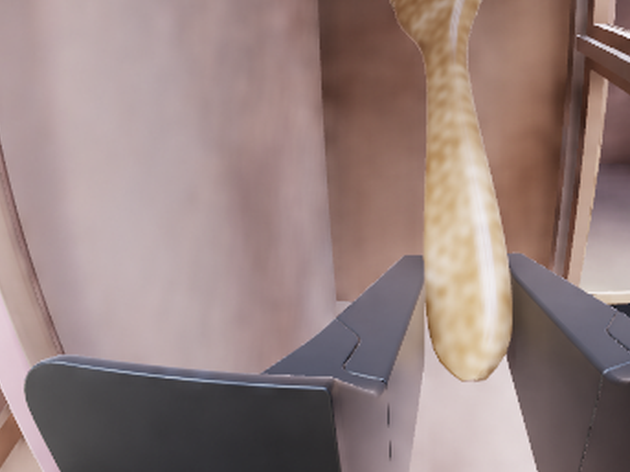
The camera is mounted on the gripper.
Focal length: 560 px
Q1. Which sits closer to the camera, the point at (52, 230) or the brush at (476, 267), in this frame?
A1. Going with the point at (52, 230).

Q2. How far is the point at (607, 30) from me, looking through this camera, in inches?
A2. Close to 6.6 in.

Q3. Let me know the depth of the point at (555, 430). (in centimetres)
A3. Its depth is about 7.3 cm.

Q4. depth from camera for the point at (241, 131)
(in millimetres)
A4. Maybe 132 mm.

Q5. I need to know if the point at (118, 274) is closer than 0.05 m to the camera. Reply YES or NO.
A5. NO.

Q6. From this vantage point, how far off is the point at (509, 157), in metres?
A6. Roughly 0.230 m.

